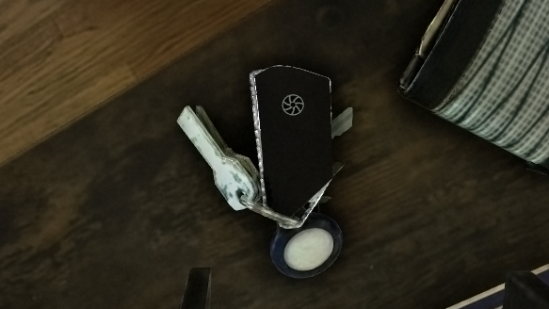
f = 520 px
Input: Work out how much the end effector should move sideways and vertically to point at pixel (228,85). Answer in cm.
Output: 4.4 centimetres to the left and 5.3 centimetres up should do it.
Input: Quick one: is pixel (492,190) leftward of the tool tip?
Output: No.
